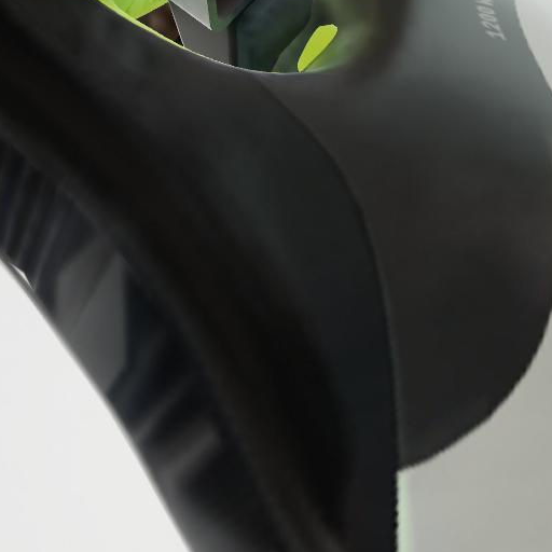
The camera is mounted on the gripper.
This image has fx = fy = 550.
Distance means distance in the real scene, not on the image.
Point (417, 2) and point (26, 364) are 24.7 cm apart.
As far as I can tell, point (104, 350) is 7.8 cm from the camera.
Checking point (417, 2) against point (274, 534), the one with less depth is point (274, 534).
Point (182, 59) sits 8.6 cm from the camera.
